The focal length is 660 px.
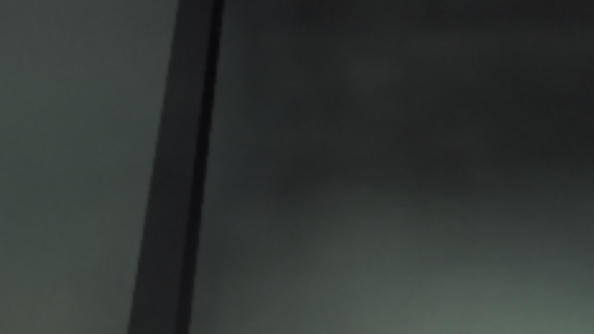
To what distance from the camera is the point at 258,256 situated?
74.5cm

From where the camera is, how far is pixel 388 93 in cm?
85.2

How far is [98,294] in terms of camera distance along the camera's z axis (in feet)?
2.441

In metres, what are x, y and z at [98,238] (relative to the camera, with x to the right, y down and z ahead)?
(-0.222, 0.084, 0.784)

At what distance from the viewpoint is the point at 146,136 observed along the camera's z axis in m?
0.858

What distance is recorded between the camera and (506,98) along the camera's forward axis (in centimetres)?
82.5

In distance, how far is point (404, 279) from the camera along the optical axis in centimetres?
70.6

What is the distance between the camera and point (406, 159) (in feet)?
2.599

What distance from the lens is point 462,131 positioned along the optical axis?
2.641ft

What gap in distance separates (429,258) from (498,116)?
0.220 m

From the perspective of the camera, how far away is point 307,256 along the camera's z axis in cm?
73.7

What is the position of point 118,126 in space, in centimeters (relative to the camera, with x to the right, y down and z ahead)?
(-21.8, -4.8, 87.2)

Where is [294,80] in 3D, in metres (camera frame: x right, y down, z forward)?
(0.000, -0.111, 0.881)
